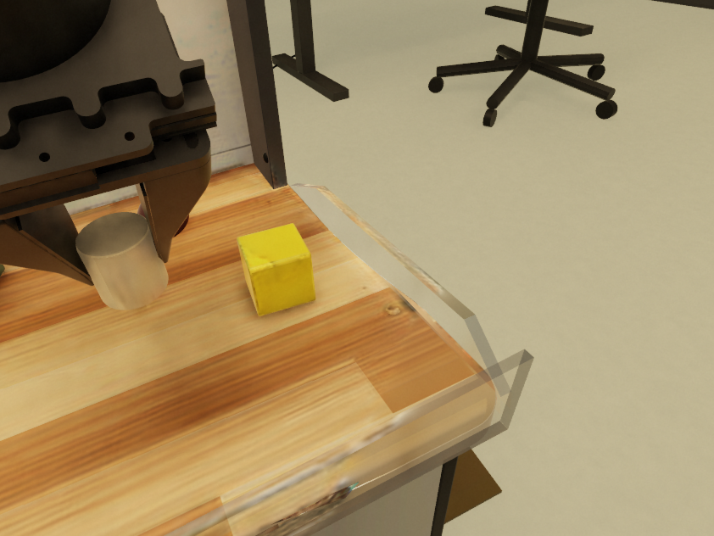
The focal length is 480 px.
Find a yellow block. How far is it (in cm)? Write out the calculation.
Position in the image: (284, 275)
Edges: (268, 229), (288, 307)
Apparent size = √((288 − 268)² + (307 − 229)²) = 81 px
Real size ≈ 3.9 cm
Distance = focal length × real size / apparent size = 480 × 3.9 / 81 = 23.1 cm
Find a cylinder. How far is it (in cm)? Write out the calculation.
Position in the image: (104, 246)
Edges: (103, 216), (140, 306)
Apparent size = √((140 − 103)² + (306 − 216)²) = 97 px
Real size ≈ 4.0 cm
Distance = focal length × real size / apparent size = 480 × 4.0 / 97 = 19.8 cm
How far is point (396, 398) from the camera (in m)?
0.19
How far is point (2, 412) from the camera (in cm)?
20.0
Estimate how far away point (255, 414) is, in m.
0.19
